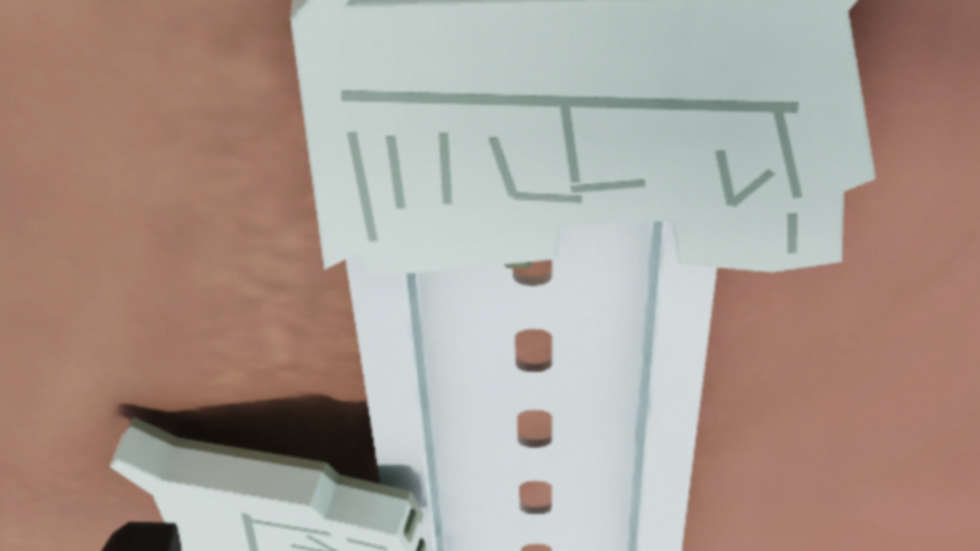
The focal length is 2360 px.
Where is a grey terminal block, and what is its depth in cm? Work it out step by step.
Position in the image: (392, 81)
Endpoints: (299, 87), (861, 98)
Span in pixels = sqrt((861 - 299)^2 + (98 - 87)^2) = 562 px
Actual span ≈ 4.6 cm
Distance = focal length * actual span / span in pixels = 2360 * 4.6 / 562 = 19.3 cm
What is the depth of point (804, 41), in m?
0.187
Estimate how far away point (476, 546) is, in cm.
30.0
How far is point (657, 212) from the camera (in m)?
0.201
